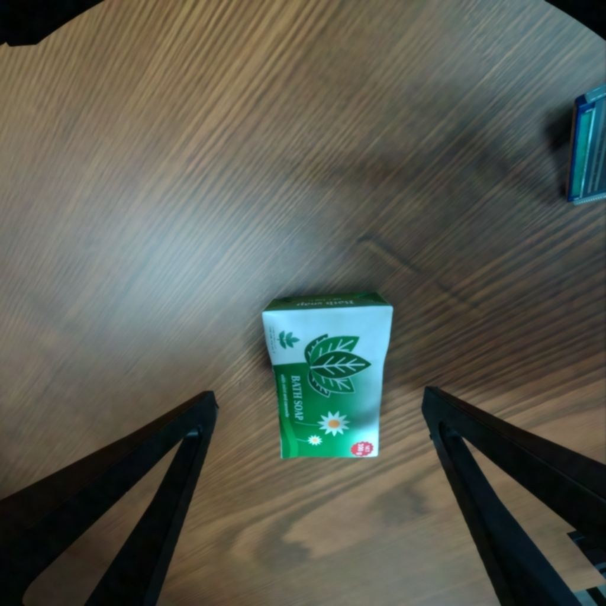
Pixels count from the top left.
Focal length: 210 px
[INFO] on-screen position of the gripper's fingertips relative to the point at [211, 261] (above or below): below
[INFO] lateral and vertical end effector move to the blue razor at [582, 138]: 87 mm to the right and 102 mm up
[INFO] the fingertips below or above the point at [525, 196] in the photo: below
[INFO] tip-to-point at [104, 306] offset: 119 mm to the left, 32 mm up and 34 mm forward
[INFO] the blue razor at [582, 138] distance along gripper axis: 11 mm
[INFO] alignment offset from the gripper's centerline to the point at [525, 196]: 90 mm to the right and 87 mm up
